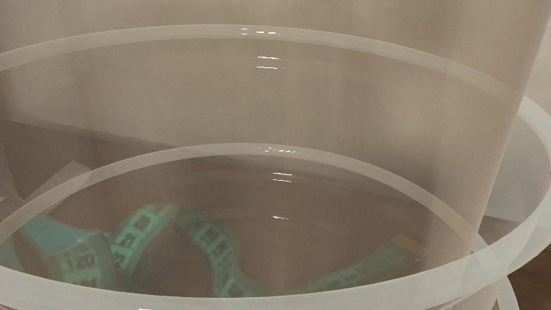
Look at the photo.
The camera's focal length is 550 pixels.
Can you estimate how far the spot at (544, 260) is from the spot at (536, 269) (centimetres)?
0.9 cm
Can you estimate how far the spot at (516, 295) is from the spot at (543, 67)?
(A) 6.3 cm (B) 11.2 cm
B
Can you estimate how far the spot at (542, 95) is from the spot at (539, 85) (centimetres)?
0.5 cm
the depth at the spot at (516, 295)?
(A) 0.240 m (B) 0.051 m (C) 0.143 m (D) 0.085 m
A
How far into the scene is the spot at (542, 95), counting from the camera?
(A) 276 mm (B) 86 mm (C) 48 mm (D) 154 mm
A
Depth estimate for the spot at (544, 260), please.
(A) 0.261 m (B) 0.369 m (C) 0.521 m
A
